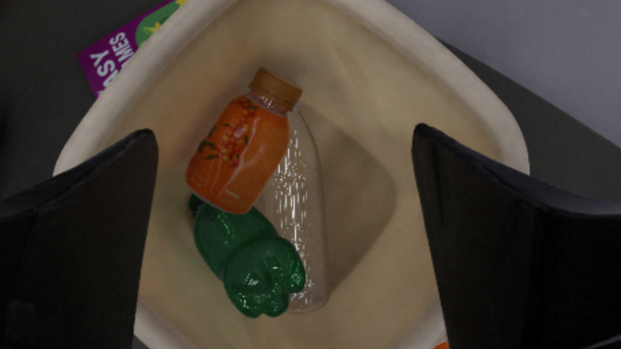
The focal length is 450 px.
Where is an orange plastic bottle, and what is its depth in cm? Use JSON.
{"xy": [250, 161], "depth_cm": 34.9}
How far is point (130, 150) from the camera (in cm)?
12.5
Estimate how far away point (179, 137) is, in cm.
34.0
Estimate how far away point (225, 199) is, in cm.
35.0
